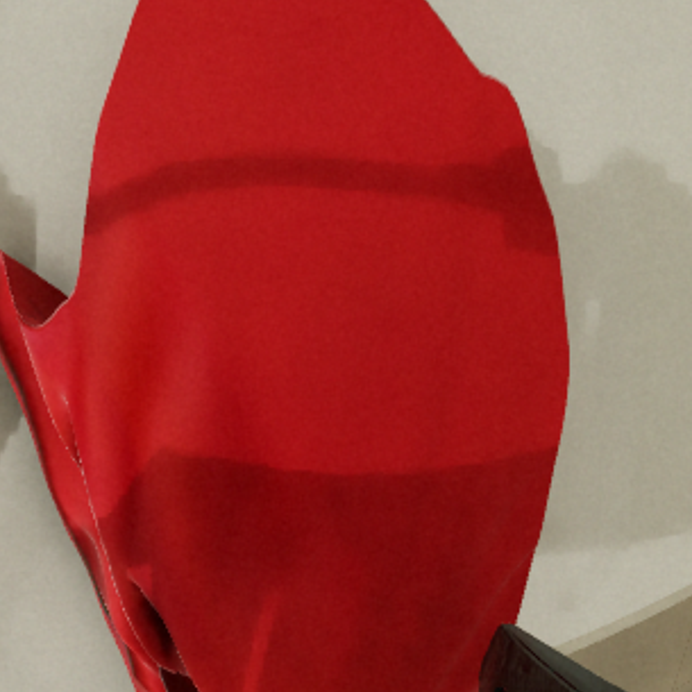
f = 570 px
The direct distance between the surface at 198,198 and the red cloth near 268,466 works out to 44 millimetres.
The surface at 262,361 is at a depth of 88 millimetres.
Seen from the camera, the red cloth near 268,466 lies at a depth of 88 millimetres.
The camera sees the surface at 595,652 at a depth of 1346 millimetres.
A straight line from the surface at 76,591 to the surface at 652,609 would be 259 millimetres long.
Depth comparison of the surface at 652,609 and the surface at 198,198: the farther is the surface at 652,609.
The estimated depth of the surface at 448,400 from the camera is 94 millimetres.
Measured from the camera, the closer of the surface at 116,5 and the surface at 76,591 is the surface at 116,5.
